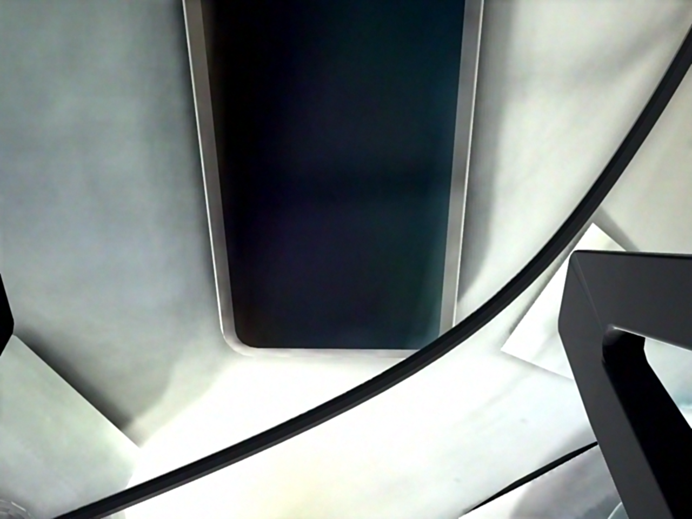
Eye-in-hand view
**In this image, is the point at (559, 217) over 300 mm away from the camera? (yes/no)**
No

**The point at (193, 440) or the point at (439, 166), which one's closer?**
The point at (439, 166)

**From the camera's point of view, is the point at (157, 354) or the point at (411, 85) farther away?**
The point at (157, 354)

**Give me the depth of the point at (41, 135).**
182 mm

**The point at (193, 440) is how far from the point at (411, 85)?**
174 mm

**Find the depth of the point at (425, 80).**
157 mm

